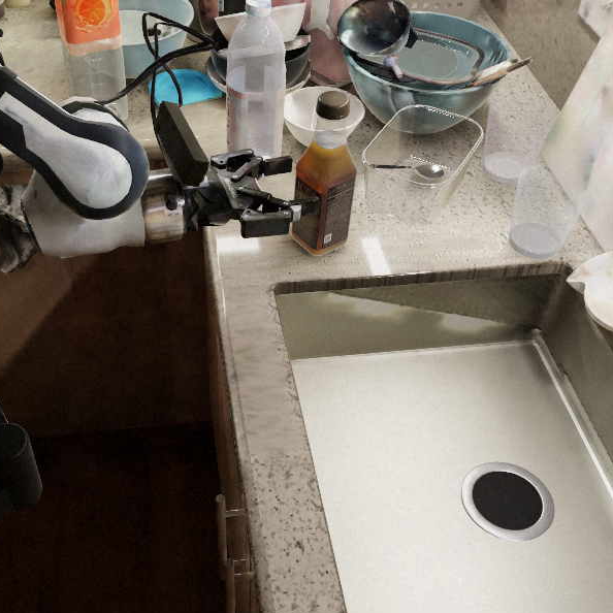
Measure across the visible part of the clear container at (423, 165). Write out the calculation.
True span ≈ 13.7 cm
Endpoints: (372, 140), (459, 184)
Span in pixels = √((459 − 372)² + (184 − 140)²) = 97 px
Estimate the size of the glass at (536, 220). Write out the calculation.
True span ≈ 12.5 cm
Endpoints: (519, 254), (563, 167)
Span in pixels = √((563 − 519)² + (254 − 167)²) = 97 px
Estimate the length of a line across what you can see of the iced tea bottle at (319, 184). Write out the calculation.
True span ≈ 7.6 cm
Endpoints: (295, 181), (354, 190)
Span in pixels = √((354 − 295)² + (190 − 181)²) = 60 px
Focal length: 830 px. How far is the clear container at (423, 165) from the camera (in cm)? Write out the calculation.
Depth = focal length × true span ÷ span in pixels = 830 × 13.7 ÷ 97 = 117.2 cm
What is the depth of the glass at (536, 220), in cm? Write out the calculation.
Depth = focal length × true span ÷ span in pixels = 830 × 12.5 ÷ 97 = 107.0 cm
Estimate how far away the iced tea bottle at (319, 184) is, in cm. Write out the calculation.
Depth = focal length × true span ÷ span in pixels = 830 × 7.6 ÷ 60 = 105.1 cm
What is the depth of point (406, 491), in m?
1.032
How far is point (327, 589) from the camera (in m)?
0.776
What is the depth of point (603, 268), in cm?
107.4
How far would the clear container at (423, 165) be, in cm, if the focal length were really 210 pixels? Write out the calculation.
Depth = focal length × true span ÷ span in pixels = 210 × 13.7 ÷ 97 = 29.7 cm
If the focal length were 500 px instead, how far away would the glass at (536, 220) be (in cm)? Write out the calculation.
Depth = focal length × true span ÷ span in pixels = 500 × 12.5 ÷ 97 = 64.4 cm
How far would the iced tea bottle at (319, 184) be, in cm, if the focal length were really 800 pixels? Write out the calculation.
Depth = focal length × true span ÷ span in pixels = 800 × 7.6 ÷ 60 = 101.3 cm
